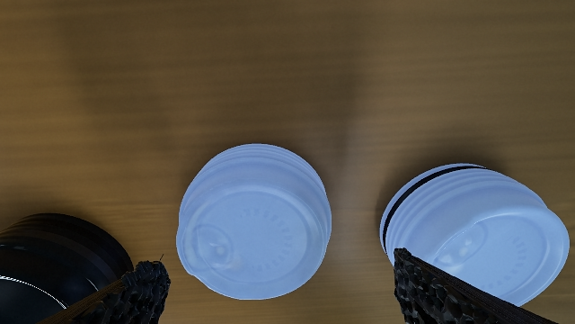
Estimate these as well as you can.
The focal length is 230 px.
Of the white lid @ (389, 229) and point (462, 202), the camera is farther from the white lid @ (389, 229).
The estimated depth of the black lid @ (76, 247) from the camera is 5.0 inches.
For point (458, 217) versus point (70, 226), closer to the camera is point (458, 217).
